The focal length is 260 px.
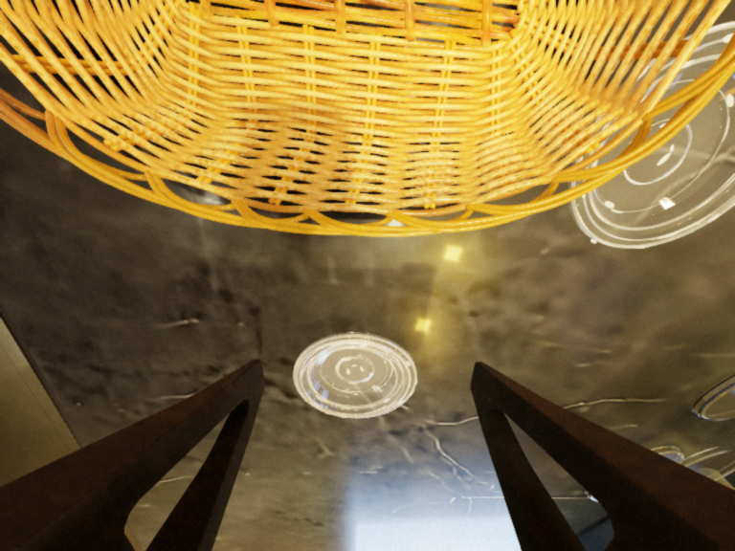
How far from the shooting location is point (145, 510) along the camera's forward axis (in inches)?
13.43

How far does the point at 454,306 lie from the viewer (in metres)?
0.178

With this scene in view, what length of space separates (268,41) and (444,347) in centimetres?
19.9

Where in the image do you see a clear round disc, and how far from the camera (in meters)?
(341, 382), 0.211 meters

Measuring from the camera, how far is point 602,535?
0.351 m

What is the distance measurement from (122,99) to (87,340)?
0.183m

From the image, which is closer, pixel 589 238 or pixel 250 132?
pixel 250 132

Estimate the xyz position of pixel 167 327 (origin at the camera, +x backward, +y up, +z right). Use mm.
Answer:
(-187, -37, -143)

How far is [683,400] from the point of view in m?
0.228

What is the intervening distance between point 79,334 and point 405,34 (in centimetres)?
27.6

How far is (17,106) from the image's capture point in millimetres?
84

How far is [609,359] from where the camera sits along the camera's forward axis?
8.00 inches

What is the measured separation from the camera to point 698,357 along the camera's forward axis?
202 millimetres

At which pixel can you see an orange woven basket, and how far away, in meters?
[475,119], 0.118 meters

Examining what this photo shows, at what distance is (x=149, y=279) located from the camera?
0.168 m

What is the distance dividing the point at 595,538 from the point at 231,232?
0.584m

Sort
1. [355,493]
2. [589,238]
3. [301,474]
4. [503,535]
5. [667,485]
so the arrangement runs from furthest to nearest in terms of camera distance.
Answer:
1. [503,535]
2. [355,493]
3. [301,474]
4. [589,238]
5. [667,485]

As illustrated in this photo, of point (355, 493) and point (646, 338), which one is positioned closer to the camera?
point (646, 338)

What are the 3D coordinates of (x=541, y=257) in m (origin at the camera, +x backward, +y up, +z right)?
(-0.160, 0.011, 0.106)
